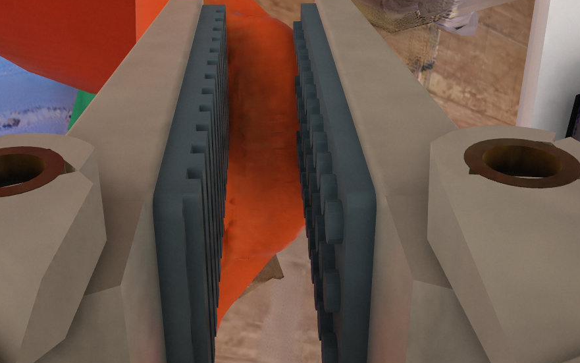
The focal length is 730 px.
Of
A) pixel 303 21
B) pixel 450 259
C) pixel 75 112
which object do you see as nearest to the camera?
pixel 450 259

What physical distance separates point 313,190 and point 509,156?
0.094 feet

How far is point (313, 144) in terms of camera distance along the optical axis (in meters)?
0.063

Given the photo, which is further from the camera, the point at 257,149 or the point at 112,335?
the point at 257,149

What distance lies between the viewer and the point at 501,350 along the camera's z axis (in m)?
0.030

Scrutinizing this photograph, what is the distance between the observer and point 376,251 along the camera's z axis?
0.160 ft

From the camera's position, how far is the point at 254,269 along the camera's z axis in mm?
109

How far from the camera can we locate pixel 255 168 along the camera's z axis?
0.097 meters

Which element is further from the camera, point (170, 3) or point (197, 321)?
point (170, 3)

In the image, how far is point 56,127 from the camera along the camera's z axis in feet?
1.621

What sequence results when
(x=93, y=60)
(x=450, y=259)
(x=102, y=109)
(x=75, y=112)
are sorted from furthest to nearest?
(x=75, y=112), (x=93, y=60), (x=102, y=109), (x=450, y=259)

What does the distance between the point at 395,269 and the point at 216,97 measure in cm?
3.5

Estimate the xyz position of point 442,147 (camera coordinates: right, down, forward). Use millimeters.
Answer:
(8, -2, 40)

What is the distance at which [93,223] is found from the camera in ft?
0.119

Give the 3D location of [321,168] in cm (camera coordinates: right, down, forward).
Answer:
(0.3, -0.1, 5.8)

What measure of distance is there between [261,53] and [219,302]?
38mm

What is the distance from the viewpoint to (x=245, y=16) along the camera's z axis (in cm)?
10.1

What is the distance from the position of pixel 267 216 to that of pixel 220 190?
2.1 centimetres

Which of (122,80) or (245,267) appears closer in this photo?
(122,80)

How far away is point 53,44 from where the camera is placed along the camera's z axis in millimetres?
345

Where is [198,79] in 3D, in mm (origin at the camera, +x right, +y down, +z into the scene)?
(-9, -10, 69)

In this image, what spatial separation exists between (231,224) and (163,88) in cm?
4.1
